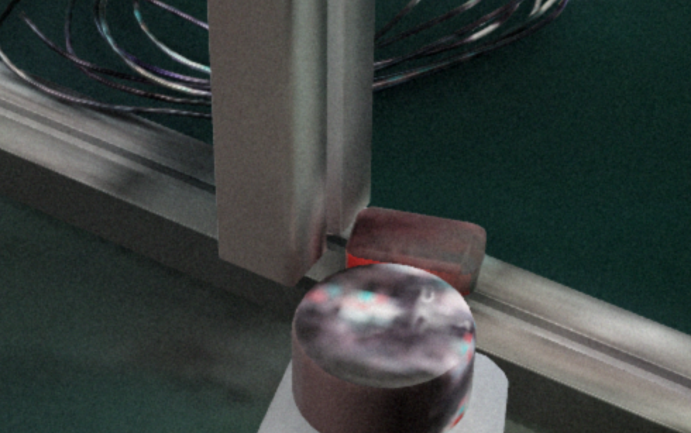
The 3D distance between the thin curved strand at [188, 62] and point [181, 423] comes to fifteen centimetres.
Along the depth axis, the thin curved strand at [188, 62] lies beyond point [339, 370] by twenty-four centimetres.
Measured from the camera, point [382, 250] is fifty-nine centimetres away.
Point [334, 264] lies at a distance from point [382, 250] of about two centimetres.
